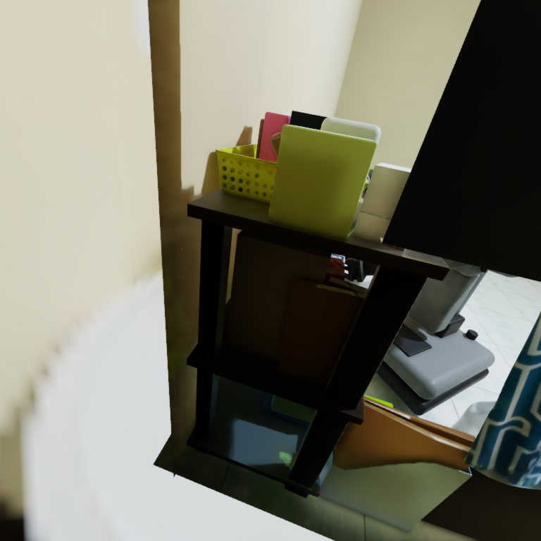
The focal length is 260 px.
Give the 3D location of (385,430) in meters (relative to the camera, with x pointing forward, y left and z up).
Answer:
(0.598, -0.261, -0.361)

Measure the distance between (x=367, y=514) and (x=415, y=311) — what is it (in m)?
0.702

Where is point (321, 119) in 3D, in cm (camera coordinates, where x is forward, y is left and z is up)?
(45.3, -8.8, 25.9)

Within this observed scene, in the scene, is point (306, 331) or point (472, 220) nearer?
point (472, 220)

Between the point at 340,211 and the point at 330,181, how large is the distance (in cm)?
4.3

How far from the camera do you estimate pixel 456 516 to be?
0.692 meters

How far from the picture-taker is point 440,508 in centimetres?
69.3

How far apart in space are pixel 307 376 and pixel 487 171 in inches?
18.42

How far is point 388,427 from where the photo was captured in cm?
59.2

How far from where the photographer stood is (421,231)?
12.56 inches

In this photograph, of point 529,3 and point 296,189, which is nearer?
point 529,3

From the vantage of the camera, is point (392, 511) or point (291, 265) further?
point (392, 511)

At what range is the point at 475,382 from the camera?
109.5 cm

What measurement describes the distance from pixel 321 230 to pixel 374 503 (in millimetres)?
765

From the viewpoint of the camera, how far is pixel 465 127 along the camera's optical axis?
10.41 inches

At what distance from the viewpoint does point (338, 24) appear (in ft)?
4.636

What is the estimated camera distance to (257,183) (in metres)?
0.462

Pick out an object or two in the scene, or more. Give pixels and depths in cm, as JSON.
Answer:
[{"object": "grey-green panel", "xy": [418, 484], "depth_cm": 61.1}, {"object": "reddish-brown box", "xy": [317, 315], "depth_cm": 49.3}, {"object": "yellow-green container", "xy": [307, 194], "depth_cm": 36.3}]
